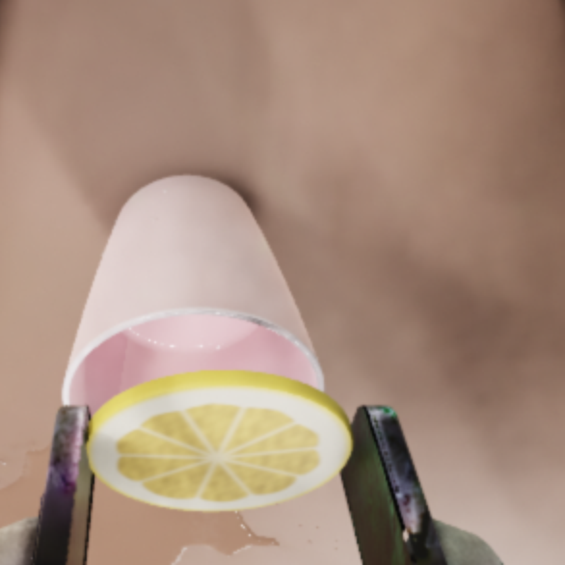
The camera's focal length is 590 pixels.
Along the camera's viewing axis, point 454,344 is thirty centimetres out.
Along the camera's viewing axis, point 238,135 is twenty-one centimetres out.
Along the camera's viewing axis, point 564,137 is twenty-three centimetres out.
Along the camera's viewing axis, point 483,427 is thirty-five centimetres out.
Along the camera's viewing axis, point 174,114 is twenty centimetres out.
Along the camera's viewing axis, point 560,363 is thirty-two centimetres out.
